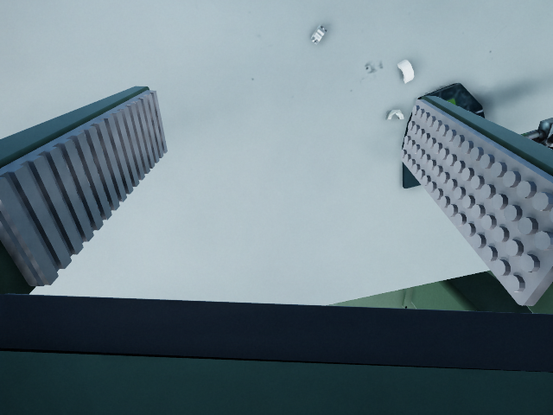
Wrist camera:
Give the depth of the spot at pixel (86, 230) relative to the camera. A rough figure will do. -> 6cm
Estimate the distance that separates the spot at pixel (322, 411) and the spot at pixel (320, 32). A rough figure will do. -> 32cm
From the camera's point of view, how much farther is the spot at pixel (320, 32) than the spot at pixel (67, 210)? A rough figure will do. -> 22cm
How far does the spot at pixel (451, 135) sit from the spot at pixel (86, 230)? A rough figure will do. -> 9cm
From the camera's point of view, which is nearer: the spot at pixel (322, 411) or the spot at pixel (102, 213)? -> the spot at pixel (322, 411)
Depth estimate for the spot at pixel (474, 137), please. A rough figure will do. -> 7cm
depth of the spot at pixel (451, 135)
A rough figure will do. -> 8cm
